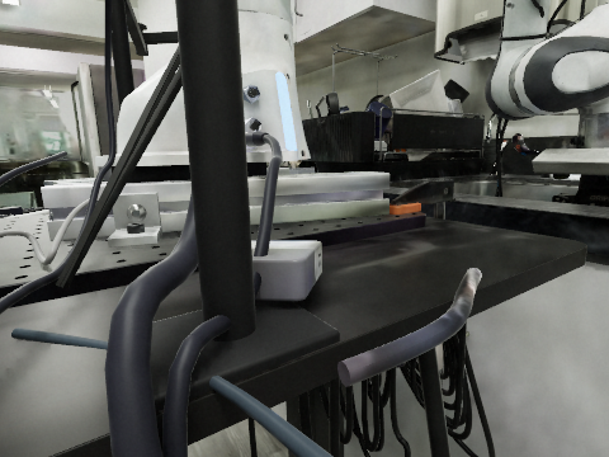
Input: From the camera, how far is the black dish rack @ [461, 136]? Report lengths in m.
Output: 0.967
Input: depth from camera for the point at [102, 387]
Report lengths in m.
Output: 0.134
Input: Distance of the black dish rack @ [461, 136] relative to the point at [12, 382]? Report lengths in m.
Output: 1.028
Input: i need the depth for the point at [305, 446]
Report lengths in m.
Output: 0.082
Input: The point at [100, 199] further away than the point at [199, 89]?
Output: Yes.
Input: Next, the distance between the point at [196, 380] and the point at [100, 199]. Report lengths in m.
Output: 0.104
